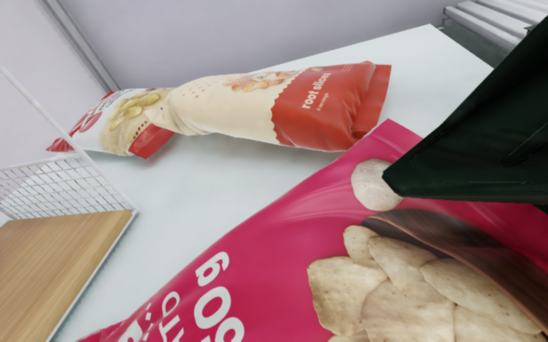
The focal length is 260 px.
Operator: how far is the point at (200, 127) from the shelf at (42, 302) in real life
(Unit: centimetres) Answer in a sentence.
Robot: Measured point to point, the shelf at (42, 302) and the point at (200, 127) are 21.3 centimetres apart.
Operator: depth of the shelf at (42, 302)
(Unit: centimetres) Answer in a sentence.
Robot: Relative to the camera, the shelf at (42, 302) sits at a depth of 20.3 centimetres.
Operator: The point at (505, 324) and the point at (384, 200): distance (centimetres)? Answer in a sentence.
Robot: Measured in 3D, the distance from the point at (505, 324) to the point at (384, 200) is 6.1 centimetres.
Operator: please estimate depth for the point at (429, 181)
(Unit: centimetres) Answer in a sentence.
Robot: The camera sees the point at (429, 181) at a depth of 8.6 centimetres.
